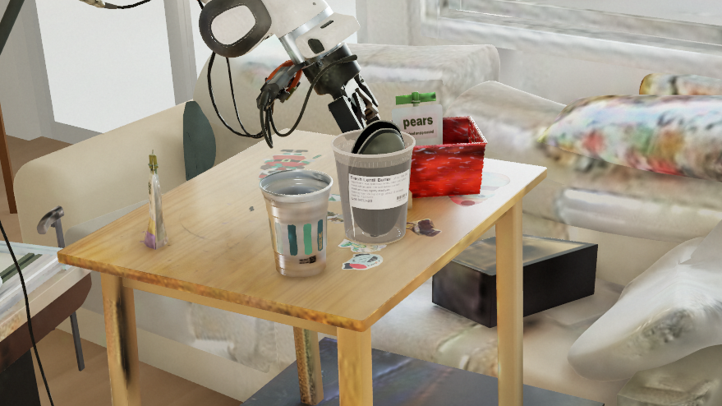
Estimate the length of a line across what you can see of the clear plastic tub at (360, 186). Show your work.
Real size ≈ 9.9 cm
Edges: (338, 185), (409, 189)
Size in pixels = √((409 − 338)² + (189 − 185)²) = 71 px
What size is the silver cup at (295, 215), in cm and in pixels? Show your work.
Real size ≈ 14.8 cm
Edges: (295, 169), (295, 277)
Size in pixels = 277 − 169 = 108 px
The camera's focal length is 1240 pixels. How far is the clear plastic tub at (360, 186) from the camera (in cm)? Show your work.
Distance = focal length × real size ÷ size in pixels = 1240 × 9.9 ÷ 71 = 172.9 cm
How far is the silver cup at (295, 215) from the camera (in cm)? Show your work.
Distance = focal length × real size ÷ size in pixels = 1240 × 14.8 ÷ 108 = 169.9 cm
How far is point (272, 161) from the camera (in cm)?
206.8
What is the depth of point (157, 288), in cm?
177.6
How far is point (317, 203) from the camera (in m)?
1.60
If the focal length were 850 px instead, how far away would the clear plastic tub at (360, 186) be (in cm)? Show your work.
Distance = focal length × real size ÷ size in pixels = 850 × 9.9 ÷ 71 = 118.5 cm
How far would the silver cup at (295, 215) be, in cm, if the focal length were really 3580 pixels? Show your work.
Distance = focal length × real size ÷ size in pixels = 3580 × 14.8 ÷ 108 = 490.6 cm
